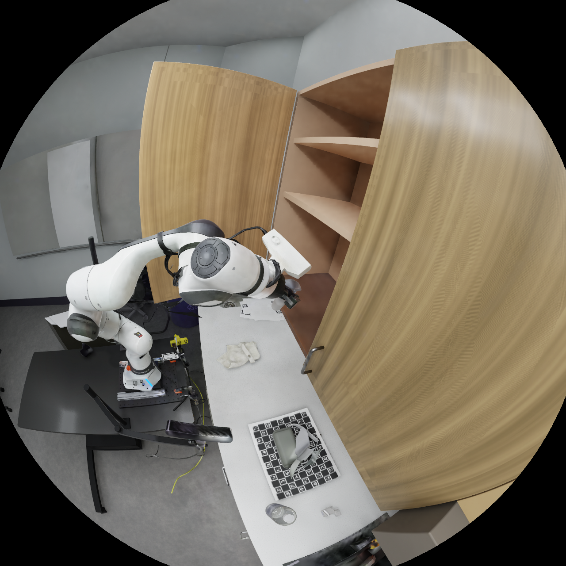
Operator: What's the camera depth reading for the water bottle @ (x=275, y=511), in inches? Answer in JSON.
Robot: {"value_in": 14.0}
Operator: Next: the grey-green rounded box @ (x=291, y=446) or the beige folded fabric @ (x=238, y=354), which is closer to the camera? Answer in JSON.
Robot: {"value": "grey-green rounded box"}
Operator: Which is closest to the camera between pixel (x=284, y=84) and pixel (x=346, y=165)? Answer in JSON.
Robot: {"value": "pixel (x=346, y=165)"}
Operator: Find the distance between pixel (x=295, y=375) and the camera. Measure in inches. Answer in JSON.
Robot: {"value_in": 42.2}
Operator: What's the depth of pixel (x=126, y=444) in this frame, in inches? Answer in JSON.
Robot: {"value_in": 35.4}
Operator: I want to know how far pixel (x=315, y=284) is from the camera. Measure in inches. Answer in JSON.
Robot: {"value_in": 35.5}
